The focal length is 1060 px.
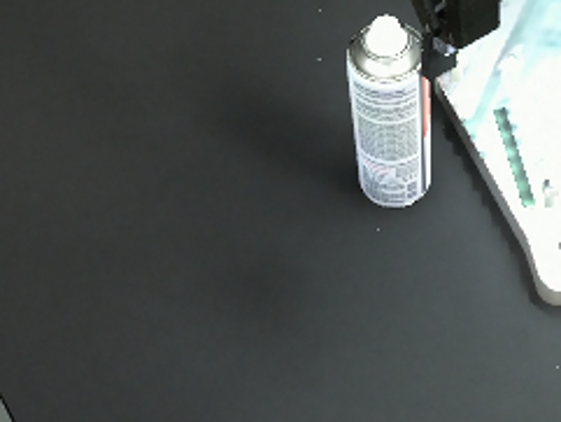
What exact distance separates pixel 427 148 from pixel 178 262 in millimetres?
196

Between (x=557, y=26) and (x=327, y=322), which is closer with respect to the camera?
(x=327, y=322)

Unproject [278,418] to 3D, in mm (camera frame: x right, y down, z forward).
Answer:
(-1, 134, 694)

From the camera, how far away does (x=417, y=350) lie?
707 mm

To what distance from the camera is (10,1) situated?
94.4 centimetres

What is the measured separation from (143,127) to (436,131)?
23.0 cm

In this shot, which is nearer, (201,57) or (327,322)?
(327,322)

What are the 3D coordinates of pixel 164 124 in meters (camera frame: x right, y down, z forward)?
(-0.090, -0.068, 0.845)

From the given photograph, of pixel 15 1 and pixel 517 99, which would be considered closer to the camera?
pixel 517 99

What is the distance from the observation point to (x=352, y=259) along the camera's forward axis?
75.3 centimetres

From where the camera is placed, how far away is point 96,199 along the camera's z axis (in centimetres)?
81.2

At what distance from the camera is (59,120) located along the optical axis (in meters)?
0.861

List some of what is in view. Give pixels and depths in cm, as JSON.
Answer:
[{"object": "mounting plate", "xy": [520, 106], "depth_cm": 78.6}]

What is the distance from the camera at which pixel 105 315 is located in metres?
0.754

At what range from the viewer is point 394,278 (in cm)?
74.0

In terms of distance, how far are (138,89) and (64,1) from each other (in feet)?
0.425

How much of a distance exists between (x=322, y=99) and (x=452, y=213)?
149 mm

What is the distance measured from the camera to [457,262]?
0.741 meters
